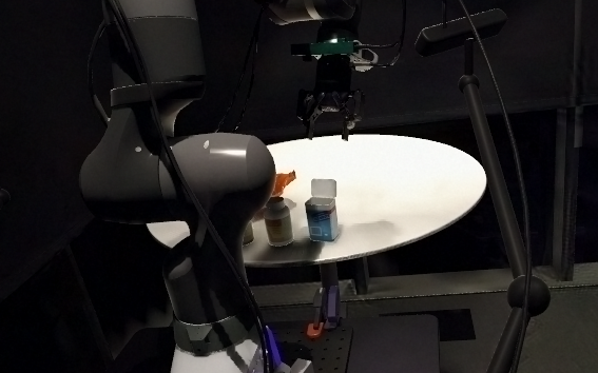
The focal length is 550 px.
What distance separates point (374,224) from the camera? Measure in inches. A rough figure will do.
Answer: I'd estimate 47 inches.
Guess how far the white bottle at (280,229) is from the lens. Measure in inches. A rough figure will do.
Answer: The white bottle at (280,229) sits about 45 inches away.
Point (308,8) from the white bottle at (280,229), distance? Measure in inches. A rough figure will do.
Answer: Roughly 17 inches in a straight line.
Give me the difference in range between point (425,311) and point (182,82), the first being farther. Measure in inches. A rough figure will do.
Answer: It's 75 inches farther away.
